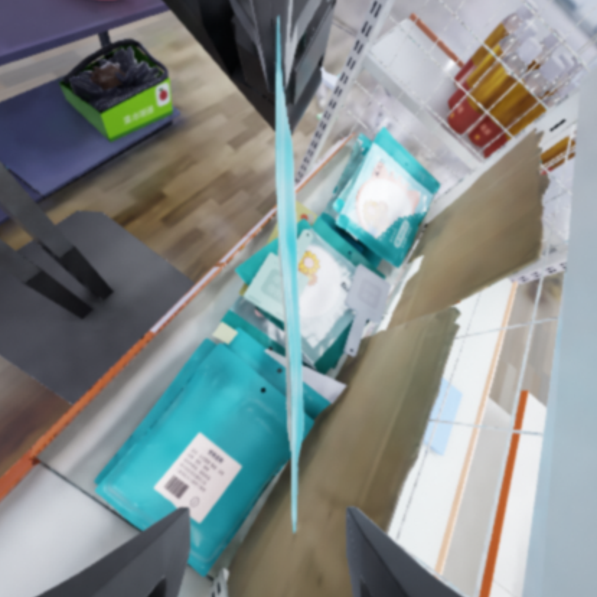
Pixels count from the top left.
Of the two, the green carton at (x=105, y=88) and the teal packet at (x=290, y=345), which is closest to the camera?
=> the teal packet
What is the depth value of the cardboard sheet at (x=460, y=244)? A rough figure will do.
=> around 45 centimeters
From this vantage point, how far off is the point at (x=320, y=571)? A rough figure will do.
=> around 21 centimeters
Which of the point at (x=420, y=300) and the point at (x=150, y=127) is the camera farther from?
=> the point at (x=150, y=127)
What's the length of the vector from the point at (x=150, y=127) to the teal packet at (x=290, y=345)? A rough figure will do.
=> around 186 centimeters
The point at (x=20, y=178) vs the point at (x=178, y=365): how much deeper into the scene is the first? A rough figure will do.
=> around 74 centimeters
